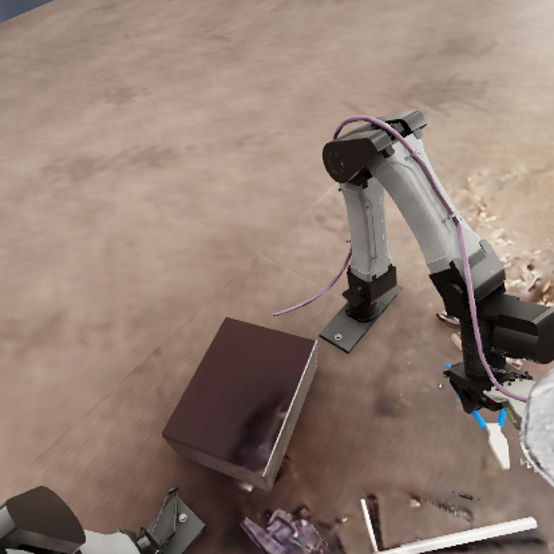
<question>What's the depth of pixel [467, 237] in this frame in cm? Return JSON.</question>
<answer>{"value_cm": 57.1}</answer>
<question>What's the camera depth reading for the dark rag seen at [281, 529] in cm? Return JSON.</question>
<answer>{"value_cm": 63.4}</answer>
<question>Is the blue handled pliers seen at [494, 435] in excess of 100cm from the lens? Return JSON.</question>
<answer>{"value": false}</answer>
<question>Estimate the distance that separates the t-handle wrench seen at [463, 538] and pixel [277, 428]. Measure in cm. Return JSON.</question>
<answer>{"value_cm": 31.7}</answer>
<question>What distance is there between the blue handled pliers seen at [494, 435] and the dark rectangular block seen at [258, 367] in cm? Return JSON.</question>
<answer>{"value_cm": 40.3}</answer>
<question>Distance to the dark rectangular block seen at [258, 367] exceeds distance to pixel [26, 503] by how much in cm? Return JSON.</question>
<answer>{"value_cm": 44.6}</answer>
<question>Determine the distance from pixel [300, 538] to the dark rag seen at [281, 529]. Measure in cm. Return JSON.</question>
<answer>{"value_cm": 3.2}</answer>
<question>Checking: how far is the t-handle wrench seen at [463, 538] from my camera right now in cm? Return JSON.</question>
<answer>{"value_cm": 59.9}</answer>
